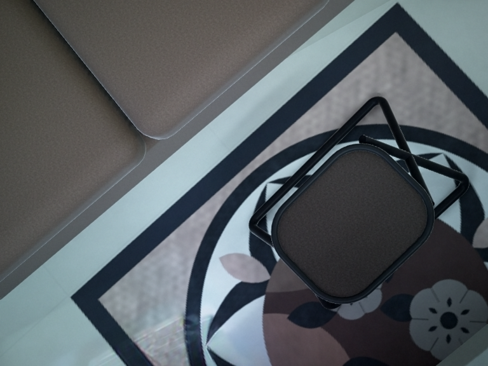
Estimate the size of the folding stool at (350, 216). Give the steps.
Actual span ≈ 41.2 cm
Edges: (294, 272), (413, 154)
Apparent span = √((413 − 294)² + (272 − 154)²) = 168 px
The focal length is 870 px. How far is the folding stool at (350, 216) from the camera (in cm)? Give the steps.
Distance = focal length × actual span ÷ apparent span = 870 × 41.2 ÷ 168 = 213.4 cm
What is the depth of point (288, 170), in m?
2.344
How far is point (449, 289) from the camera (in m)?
2.266
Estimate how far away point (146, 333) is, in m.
2.376
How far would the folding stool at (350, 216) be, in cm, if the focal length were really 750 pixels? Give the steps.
Distance = focal length × actual span ÷ apparent span = 750 × 41.2 ÷ 168 = 183.9 cm
